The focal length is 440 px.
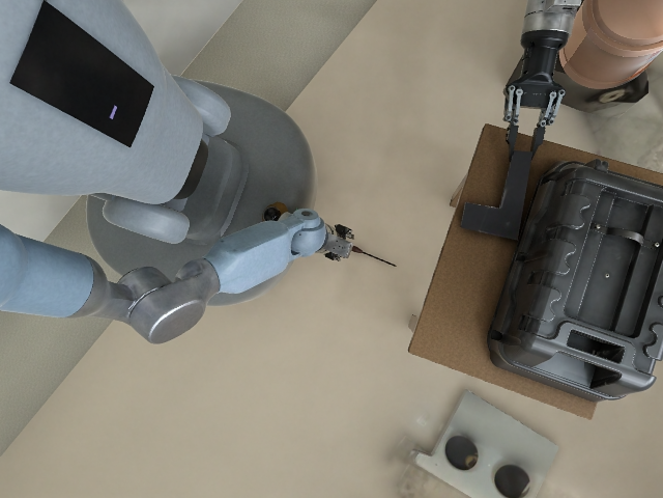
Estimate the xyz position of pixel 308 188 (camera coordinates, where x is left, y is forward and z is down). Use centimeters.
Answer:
(5.8, 110.7, -15.2)

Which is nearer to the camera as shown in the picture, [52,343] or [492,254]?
[492,254]

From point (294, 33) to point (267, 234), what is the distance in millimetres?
822

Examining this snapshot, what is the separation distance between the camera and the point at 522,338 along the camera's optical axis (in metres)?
0.646

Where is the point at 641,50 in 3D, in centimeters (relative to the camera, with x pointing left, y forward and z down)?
(-63.4, 90.3, -40.5)

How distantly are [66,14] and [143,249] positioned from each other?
0.749 meters

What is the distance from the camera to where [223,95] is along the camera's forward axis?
1105 mm

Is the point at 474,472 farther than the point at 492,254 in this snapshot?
Yes

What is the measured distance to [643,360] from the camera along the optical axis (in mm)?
617

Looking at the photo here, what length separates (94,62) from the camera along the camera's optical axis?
428mm

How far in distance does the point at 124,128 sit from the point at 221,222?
1.813 feet

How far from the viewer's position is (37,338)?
4.484 feet

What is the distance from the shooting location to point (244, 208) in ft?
3.461

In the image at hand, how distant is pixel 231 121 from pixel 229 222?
0.251 metres

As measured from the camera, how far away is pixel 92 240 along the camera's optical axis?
112.4 cm

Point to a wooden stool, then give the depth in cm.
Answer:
(454, 340), 77.4 cm

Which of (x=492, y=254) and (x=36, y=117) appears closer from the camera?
(x=36, y=117)

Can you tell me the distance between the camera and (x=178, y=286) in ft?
2.340

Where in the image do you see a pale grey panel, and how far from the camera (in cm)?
(478, 461), 114.9 cm
